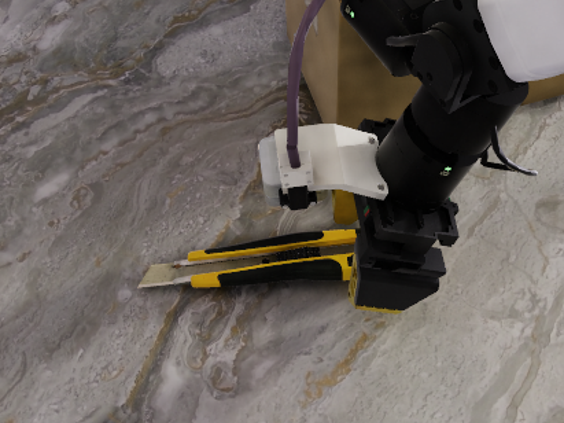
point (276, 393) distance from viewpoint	78.7 cm
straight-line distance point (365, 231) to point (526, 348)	15.4 cm
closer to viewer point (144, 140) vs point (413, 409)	point (413, 409)
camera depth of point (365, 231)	74.5 cm
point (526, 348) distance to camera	80.2 cm
